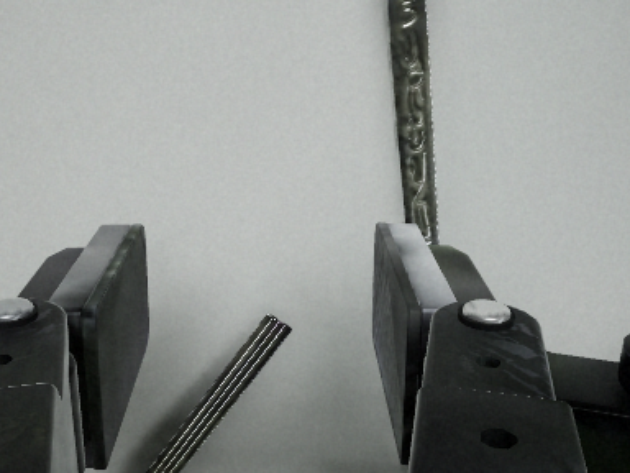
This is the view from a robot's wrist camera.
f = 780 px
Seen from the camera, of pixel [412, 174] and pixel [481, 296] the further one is pixel [412, 174].
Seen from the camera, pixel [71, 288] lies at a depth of 9.8 cm.
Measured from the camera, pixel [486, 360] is 7.8 cm away.
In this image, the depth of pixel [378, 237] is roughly 12.5 cm.
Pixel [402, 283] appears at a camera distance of 10.2 cm.
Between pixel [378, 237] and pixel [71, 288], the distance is 4.9 cm.
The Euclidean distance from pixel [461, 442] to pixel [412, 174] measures 16.2 cm.
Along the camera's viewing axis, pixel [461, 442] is 5.5 cm out.
